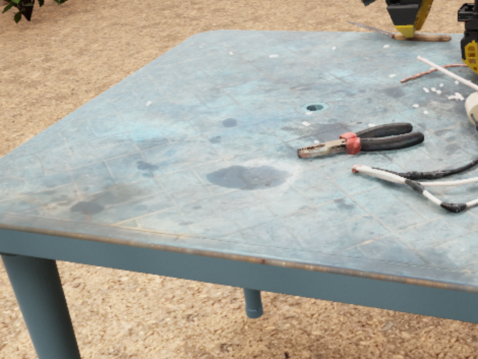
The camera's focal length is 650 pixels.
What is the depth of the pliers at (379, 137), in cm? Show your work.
True size ≈ 15.0 cm
Edges: (308, 146), (422, 133)
Size in the image = √((422 - 308)² + (146 - 133)²) = 115 px
Distance = focal length · true size / size in the image = 650 · 15.0 / 115 = 84.8 cm
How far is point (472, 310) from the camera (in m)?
0.611
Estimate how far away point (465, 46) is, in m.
0.997
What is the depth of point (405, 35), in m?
1.203
